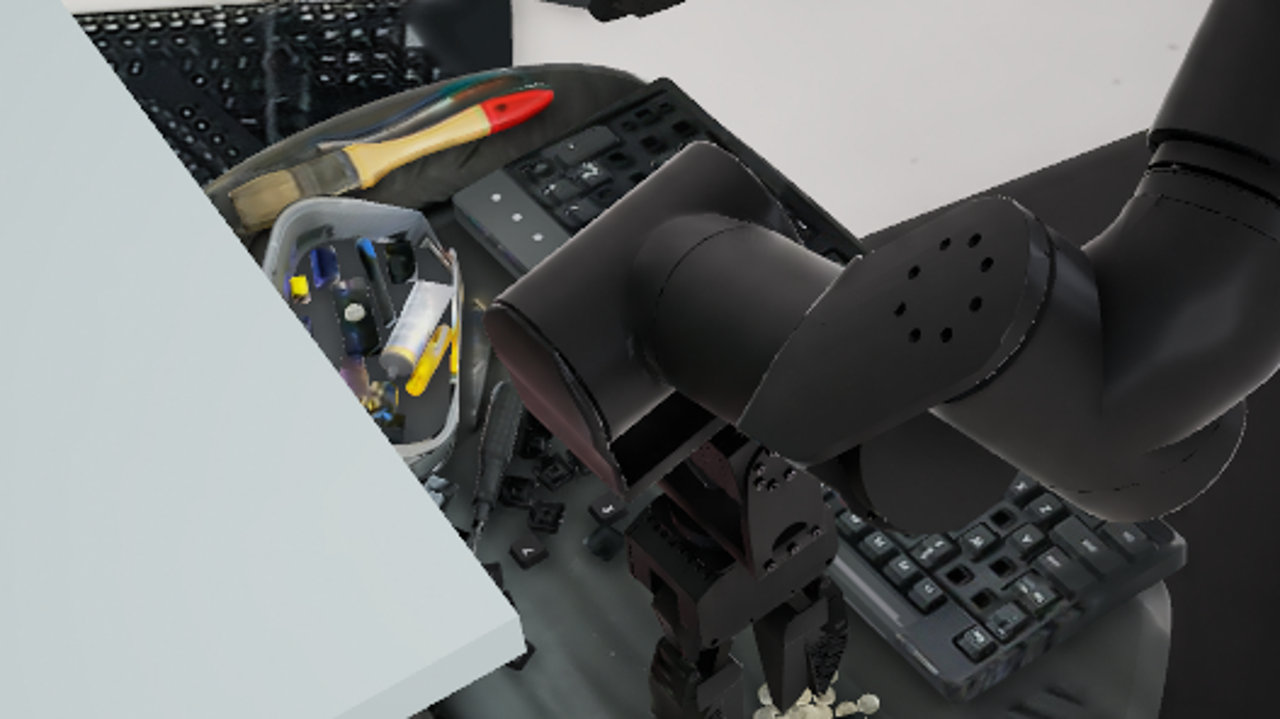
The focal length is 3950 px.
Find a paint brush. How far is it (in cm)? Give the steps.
Position in the image: (326, 178)
Edges: (236, 213), (551, 85)
Size in pixels = √((551 - 236)² + (213 - 85)²) = 340 px
Actual size ≈ 19.0 cm
Depth = focal length · actual size / size in pixels = 3950 · 19.0 / 340 = 220.7 cm
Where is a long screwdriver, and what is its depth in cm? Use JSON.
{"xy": [503, 404], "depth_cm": 205.9}
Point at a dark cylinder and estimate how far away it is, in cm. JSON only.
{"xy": [353, 292], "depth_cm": 212.7}
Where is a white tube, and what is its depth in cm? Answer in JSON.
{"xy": [416, 338], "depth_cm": 209.7}
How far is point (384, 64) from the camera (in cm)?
280.3
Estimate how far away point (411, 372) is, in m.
2.10
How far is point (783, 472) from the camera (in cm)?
168.3
